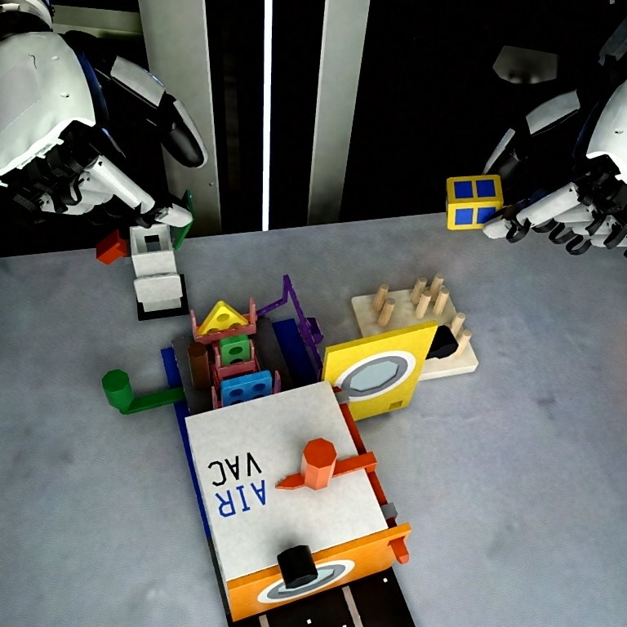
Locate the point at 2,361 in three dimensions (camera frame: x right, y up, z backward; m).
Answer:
(-0.304, -0.047, -0.652)

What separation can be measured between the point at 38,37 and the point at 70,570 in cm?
40.4

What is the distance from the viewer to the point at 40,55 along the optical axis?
43.5 cm

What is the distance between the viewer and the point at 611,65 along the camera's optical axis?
1.532 ft

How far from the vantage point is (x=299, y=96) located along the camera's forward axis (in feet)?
2.917

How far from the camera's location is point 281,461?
50.1cm

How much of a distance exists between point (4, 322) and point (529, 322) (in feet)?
1.808

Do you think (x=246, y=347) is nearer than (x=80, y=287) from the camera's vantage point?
Yes

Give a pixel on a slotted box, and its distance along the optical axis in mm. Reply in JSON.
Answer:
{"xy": [155, 284], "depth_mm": 647}

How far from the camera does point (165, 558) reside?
0.552m

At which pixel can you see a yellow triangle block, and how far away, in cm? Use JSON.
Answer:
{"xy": [227, 322], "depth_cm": 63.0}

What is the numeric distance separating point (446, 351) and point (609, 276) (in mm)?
309

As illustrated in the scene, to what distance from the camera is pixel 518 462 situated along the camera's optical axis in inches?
24.59

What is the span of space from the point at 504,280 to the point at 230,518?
437 millimetres

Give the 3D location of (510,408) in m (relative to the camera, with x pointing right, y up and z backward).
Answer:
(0.195, -0.094, -0.659)

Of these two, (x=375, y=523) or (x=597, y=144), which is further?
(x=375, y=523)

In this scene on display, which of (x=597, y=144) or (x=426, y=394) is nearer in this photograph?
(x=597, y=144)

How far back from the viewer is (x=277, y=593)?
49.5 cm

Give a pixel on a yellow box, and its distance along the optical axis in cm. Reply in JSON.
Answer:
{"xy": [472, 203], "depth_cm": 51.7}

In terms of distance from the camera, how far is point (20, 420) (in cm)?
61.6
